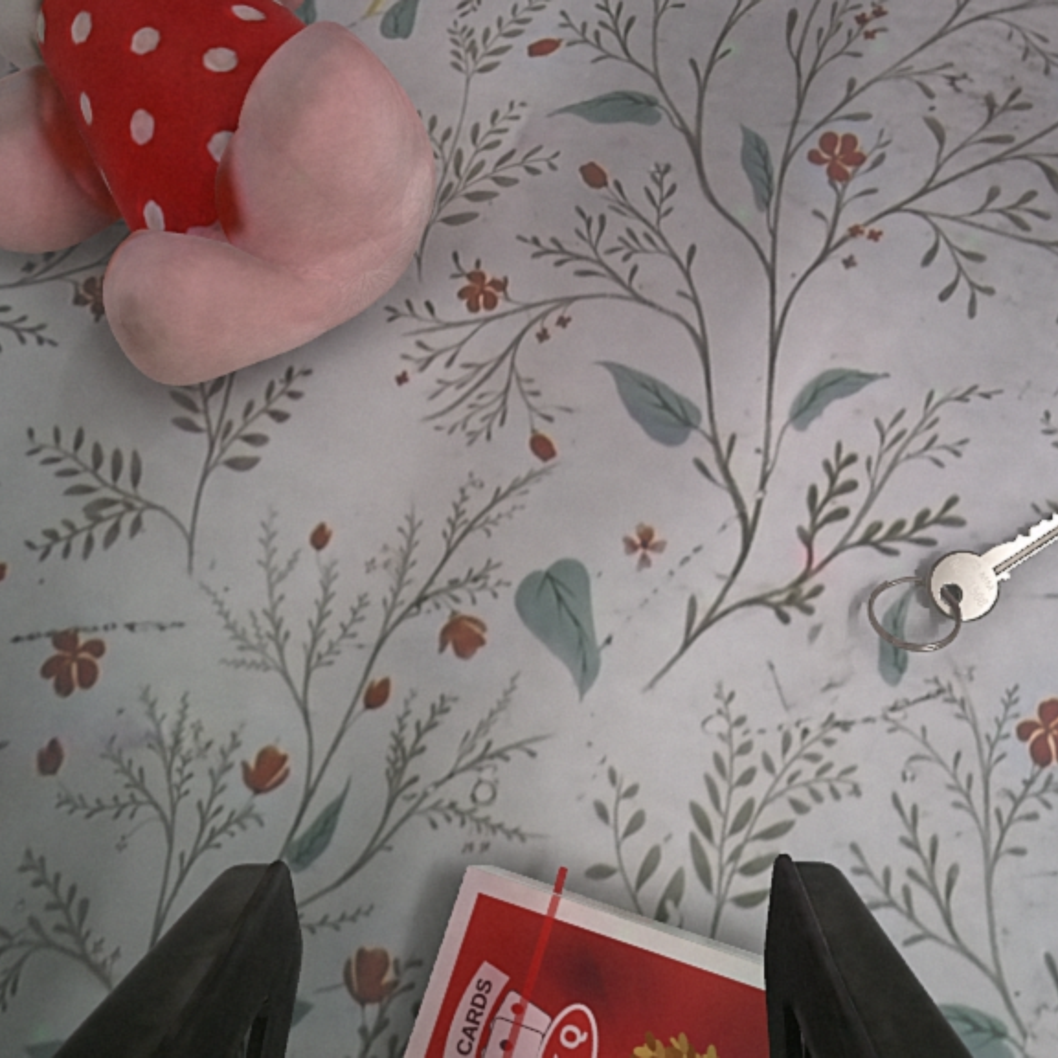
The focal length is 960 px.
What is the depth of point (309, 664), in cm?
23.7
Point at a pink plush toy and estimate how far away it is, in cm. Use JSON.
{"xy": [215, 270], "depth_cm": 21.4}
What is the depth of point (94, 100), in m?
0.225
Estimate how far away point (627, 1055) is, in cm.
18.5
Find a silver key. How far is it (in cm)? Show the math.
Location: (983, 577)
Edge pixels: (961, 549), (990, 611)
Apparent size = √((990 - 961)² + (611 - 549)²) = 68 px
Real size ≈ 1.6 cm
Depth = focal length × real size / apparent size = 960 × 1.6 / 68 = 22.6 cm
